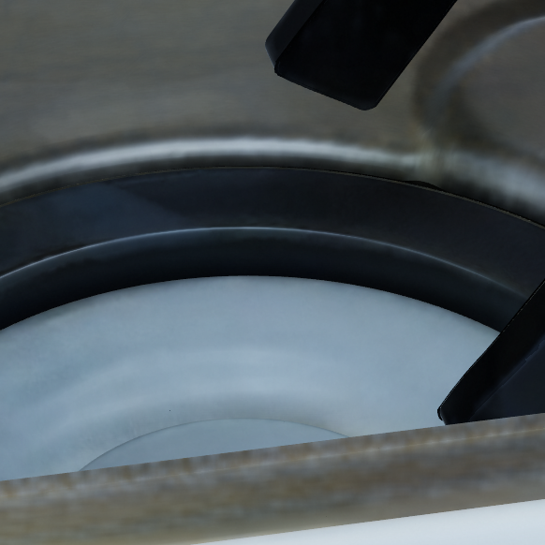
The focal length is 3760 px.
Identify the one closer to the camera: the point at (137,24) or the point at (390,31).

the point at (390,31)

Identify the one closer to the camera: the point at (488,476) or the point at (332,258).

the point at (488,476)

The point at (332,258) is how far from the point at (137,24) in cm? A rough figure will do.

7 cm

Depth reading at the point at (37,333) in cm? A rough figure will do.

68 cm

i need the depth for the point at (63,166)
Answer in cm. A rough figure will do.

70 cm

